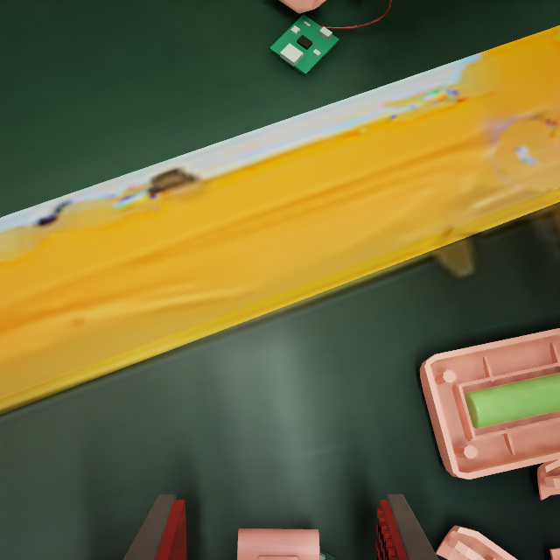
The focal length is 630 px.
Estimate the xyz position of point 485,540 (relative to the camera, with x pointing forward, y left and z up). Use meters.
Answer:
(0.220, -0.072, -0.091)

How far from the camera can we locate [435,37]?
290 mm

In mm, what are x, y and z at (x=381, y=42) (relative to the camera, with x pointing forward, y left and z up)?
(289, -47, 110)

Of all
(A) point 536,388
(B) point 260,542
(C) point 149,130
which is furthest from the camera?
(C) point 149,130

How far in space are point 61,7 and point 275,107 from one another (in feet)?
0.365

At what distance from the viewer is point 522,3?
29.6 cm

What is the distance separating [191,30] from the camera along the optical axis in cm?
28.8

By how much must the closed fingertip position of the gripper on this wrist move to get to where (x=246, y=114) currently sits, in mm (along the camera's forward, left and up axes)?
(96, 15, 146)

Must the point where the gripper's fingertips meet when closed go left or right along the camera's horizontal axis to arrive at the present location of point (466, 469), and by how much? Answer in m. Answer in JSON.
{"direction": "right", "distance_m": 0.069}

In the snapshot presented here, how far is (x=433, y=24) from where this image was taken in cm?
29.2

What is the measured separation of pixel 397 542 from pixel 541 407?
0.104 m

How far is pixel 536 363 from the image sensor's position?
0.250 m

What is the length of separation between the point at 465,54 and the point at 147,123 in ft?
0.486

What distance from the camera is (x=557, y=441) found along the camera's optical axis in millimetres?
240

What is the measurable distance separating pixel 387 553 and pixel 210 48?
8.79 inches

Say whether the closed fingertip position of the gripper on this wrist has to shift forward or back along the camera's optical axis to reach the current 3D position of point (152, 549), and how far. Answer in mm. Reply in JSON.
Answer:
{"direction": "back", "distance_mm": 30}

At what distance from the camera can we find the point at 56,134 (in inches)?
10.75

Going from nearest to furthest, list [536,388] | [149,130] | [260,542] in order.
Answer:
[260,542], [536,388], [149,130]

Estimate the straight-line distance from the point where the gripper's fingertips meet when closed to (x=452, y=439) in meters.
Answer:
0.090

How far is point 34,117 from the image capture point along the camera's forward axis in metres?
0.275

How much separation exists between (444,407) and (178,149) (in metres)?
0.154

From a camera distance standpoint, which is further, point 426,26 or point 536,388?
point 426,26

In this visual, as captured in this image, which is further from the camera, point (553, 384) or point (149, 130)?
point (149, 130)

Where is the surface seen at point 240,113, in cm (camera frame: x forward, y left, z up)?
(27.8, 1.8, 7.4)

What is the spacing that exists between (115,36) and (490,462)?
24.3cm

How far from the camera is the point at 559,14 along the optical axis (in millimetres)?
295
